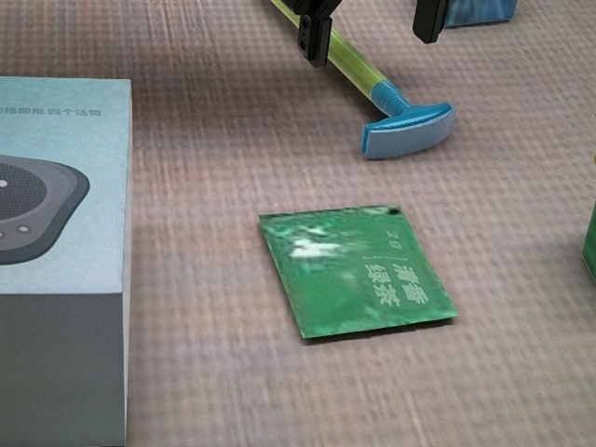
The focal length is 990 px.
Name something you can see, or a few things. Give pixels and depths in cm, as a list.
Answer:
- green flat packet (353, 264): 56.0 cm

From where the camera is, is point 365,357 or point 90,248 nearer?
point 90,248

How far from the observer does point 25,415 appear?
435mm

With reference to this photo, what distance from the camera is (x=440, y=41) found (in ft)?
2.587

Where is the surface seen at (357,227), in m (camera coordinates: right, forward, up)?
(0.035, 0.588, -0.002)

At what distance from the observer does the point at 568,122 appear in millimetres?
715

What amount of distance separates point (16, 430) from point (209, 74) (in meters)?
0.347

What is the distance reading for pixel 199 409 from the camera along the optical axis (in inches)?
18.91

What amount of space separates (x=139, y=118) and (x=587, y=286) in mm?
308

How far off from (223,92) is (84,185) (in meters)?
0.271

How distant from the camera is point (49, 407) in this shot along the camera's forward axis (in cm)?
43.3

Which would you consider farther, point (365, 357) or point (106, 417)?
point (365, 357)

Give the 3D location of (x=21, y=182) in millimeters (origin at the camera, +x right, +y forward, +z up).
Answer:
(-123, 439, 18)

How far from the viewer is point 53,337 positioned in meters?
0.405

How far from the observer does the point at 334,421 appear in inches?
19.01

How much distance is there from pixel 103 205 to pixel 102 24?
359 millimetres

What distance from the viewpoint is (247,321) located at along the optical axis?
0.529 m

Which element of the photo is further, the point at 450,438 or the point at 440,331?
the point at 440,331
